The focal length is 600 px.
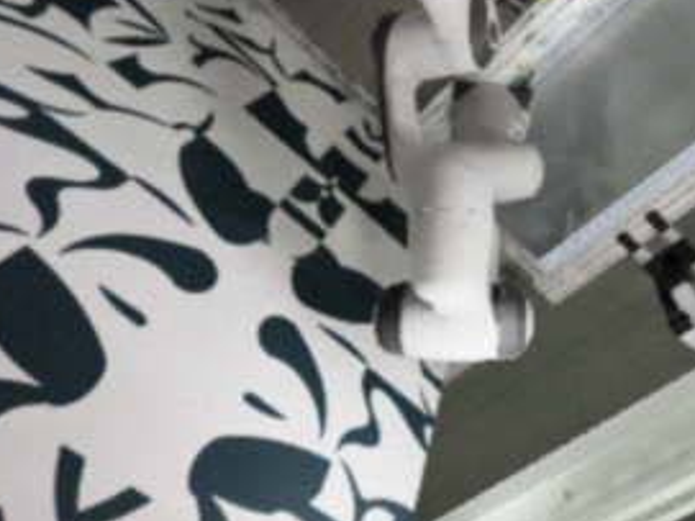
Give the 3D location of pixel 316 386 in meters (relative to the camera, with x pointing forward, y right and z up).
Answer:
(0.914, -0.030, -0.176)

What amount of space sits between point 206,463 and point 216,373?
11.4 centimetres

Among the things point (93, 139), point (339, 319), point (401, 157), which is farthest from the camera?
point (339, 319)

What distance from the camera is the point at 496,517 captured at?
623 mm

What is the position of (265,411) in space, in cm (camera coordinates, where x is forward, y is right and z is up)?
(84.1, -9.0, -19.0)

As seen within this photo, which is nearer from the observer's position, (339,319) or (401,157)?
(401,157)

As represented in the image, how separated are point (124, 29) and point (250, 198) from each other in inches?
14.20

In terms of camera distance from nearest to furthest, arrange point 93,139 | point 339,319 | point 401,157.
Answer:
point 401,157 → point 93,139 → point 339,319

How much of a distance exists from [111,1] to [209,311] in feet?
2.008

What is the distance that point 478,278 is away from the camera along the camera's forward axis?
731 mm

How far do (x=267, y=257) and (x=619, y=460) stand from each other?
0.623 metres

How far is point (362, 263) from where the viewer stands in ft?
3.747

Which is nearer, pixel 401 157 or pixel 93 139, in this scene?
pixel 401 157

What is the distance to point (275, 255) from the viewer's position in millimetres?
1015

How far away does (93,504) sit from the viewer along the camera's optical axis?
2.208 ft

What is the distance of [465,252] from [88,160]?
20.51 inches

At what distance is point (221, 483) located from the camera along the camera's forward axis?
754 mm

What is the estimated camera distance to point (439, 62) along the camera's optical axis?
0.802 metres

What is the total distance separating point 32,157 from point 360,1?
2.415 feet

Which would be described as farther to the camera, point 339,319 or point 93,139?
point 339,319

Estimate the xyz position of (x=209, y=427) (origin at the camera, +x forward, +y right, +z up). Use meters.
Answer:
(0.785, -0.145, -0.191)

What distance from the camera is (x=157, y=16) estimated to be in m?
1.200

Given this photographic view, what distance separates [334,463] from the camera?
85.7cm
